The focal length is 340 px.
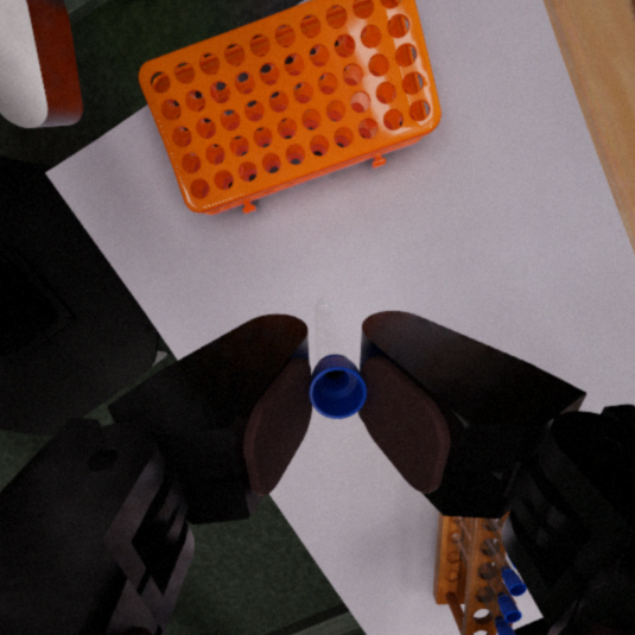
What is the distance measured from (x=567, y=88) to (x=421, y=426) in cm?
42.0

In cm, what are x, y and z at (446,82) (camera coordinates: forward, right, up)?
(33.0, 12.4, 22.7)

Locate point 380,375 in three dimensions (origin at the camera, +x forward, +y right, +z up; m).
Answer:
(0.088, 0.016, -0.015)

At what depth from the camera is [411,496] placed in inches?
16.67

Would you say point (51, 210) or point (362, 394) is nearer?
point (362, 394)

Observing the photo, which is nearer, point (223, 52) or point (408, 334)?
point (408, 334)

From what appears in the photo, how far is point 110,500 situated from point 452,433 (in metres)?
0.065

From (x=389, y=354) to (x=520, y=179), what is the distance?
0.358m

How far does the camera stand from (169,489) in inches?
2.62

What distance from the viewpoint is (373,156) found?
1.066ft

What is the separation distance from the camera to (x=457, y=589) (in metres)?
0.438

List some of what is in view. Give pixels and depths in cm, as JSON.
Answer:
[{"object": "orange plastic test tube rack", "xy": [360, 99], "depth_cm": 31.6}]

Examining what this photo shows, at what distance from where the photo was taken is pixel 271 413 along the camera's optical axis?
77 millimetres

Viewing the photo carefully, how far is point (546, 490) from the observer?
0.066m

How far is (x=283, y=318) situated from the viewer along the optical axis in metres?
0.104

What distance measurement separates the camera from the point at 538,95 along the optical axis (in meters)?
0.336

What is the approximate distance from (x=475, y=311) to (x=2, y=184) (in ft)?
2.790

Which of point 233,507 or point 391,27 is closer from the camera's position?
point 233,507
